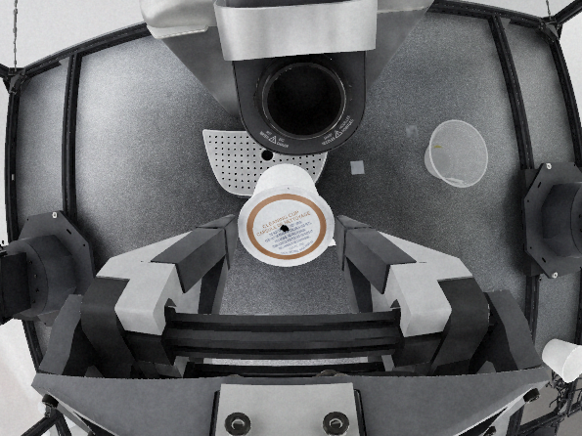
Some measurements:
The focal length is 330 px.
Which is closest to the camera between pixel x=243, y=221 and the clear plastic cup near x=461, y=145? -> Pixel x=243, y=221
Which is closest to the camera between the white cup near x=561, y=356 and the white coffee capsule near x=271, y=233? -> The white coffee capsule
Which is closest to the camera between pixel x=314, y=209 and pixel x=144, y=129? -> Pixel x=314, y=209
Which is closest to the camera between pixel x=425, y=25 and pixel x=93, y=340? -> Pixel x=93, y=340
Give me the range from the camera to pixel x=217, y=112. -> 48.8 centimetres
Estimate the camera's range to pixel x=60, y=217. -> 45.2 centimetres
Give the 3D distance separating pixel x=60, y=217 and the white cup near x=561, y=356. -> 92.7 centimetres
